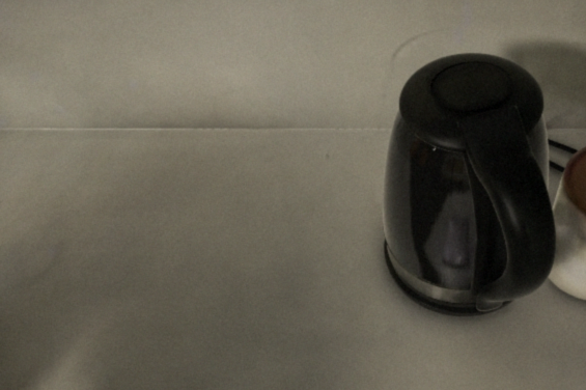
what length is the kettle at (x=464, y=233)
Answer in cm. No need to be exact. Digits only.

24

Report the depth value at the kettle at (x=464, y=233). Answer in cm. No need to be exact. Digits only.

45

